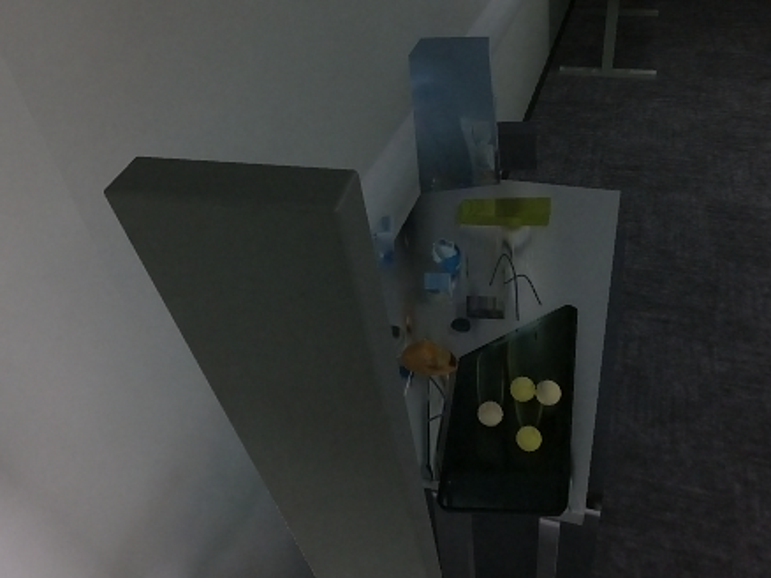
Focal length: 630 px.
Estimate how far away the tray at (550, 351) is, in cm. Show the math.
Actual size ≈ 24.2 cm
Edges: (450, 406), (571, 412)
Size in pixels = sqrt((571 - 450)^2 + (412 - 406)^2) = 121 px
Distance = focal length * actual size / size in pixels = 630 * 24.2 / 121 = 126.0 cm
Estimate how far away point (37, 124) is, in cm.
65.3
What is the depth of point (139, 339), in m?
0.837
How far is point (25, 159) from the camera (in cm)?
64.5
